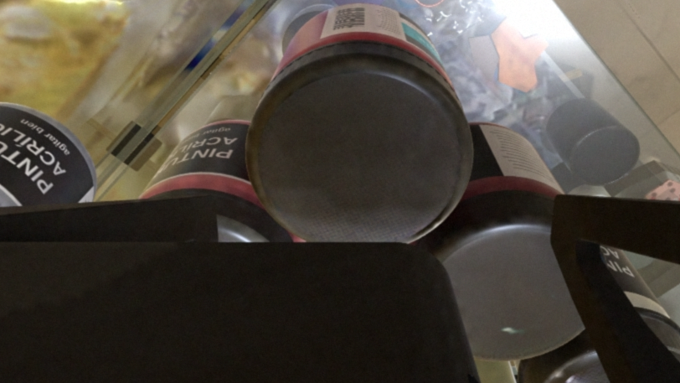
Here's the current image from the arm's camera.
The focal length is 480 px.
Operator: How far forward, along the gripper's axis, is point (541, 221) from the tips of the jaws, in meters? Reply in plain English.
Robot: Counting only the direction the gripper points, point (541, 221) is ahead of the jaw tips by 0.022 m.
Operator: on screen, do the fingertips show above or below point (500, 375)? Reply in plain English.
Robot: In the picture, the fingertips are above point (500, 375).
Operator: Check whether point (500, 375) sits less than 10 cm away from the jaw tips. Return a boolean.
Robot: false
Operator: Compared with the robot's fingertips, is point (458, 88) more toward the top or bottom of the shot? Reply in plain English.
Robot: Point (458, 88) is closer to the top edge than the robot's fingertips.
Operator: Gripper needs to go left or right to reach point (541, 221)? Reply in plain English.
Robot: Relative to the end effector, point (541, 221) falls on the right.
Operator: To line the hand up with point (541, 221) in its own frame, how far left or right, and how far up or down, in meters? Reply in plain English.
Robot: The alignment correction needed for point (541, 221) in the tool frame is 0.051 m right and 0.012 m down.
